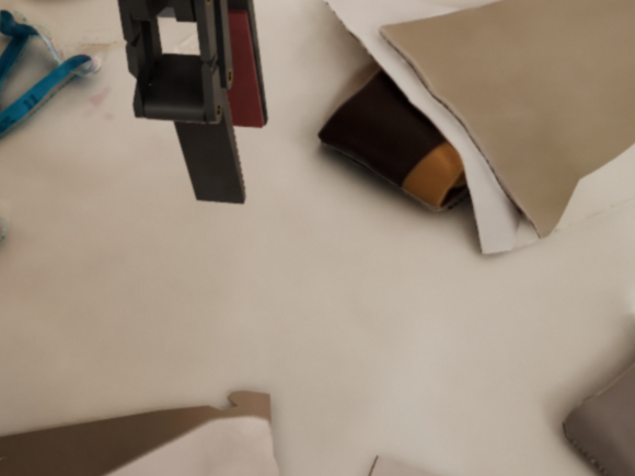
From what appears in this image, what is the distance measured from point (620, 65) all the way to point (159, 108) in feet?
1.200

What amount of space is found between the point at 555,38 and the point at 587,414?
10.86 inches

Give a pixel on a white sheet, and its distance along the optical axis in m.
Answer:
(488,205), 0.580 m

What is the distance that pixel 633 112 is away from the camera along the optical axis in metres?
0.638

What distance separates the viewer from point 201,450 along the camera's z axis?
490 mm

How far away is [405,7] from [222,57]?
309mm

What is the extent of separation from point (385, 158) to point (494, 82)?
0.095 meters

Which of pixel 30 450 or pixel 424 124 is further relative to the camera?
pixel 424 124

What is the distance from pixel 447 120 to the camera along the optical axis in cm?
60.0

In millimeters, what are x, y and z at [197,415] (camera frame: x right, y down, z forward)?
(-57, 85, 501)

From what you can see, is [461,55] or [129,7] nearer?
[129,7]

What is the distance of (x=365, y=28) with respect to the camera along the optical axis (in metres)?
0.654

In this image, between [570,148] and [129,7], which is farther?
[570,148]

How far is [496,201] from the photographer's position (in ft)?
1.916

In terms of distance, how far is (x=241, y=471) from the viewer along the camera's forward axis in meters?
0.484

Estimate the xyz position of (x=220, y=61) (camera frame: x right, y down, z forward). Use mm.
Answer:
(-38, -69, 407)

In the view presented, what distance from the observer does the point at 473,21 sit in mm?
676

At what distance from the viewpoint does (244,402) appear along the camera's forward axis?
50.6 cm
